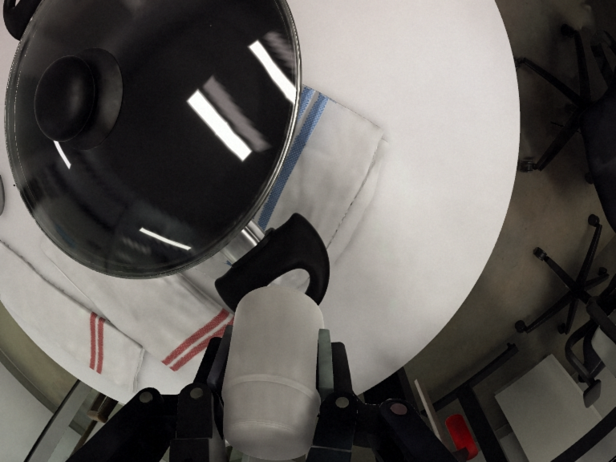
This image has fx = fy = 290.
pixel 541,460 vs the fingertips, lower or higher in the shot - lower
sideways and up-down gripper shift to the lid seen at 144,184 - left: 74 mm, up: 69 mm
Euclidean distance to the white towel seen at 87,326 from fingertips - 376 mm
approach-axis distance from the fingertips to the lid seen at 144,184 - 34 mm
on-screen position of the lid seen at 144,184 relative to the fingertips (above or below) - above
